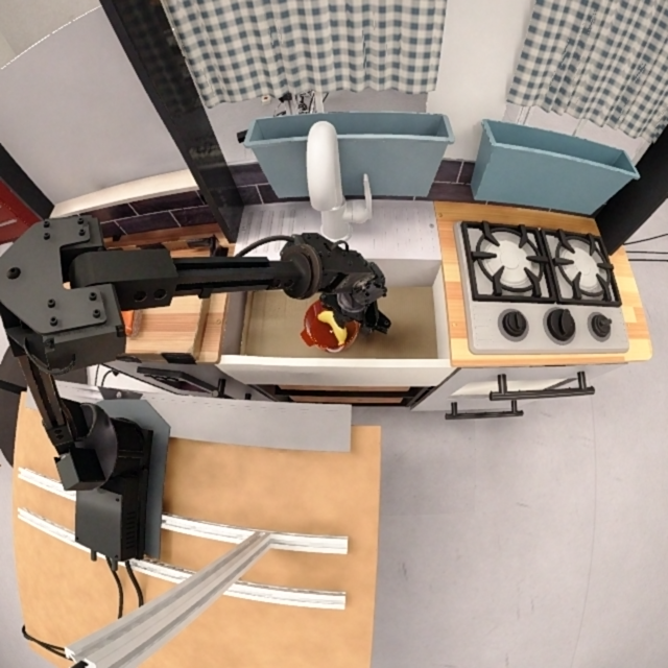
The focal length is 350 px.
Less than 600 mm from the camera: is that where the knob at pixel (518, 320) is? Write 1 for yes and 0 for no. 1
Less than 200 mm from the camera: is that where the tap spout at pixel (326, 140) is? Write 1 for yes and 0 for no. 0
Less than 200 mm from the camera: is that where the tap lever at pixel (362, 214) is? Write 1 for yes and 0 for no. 0
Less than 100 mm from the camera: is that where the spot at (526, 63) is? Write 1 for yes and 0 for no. 0
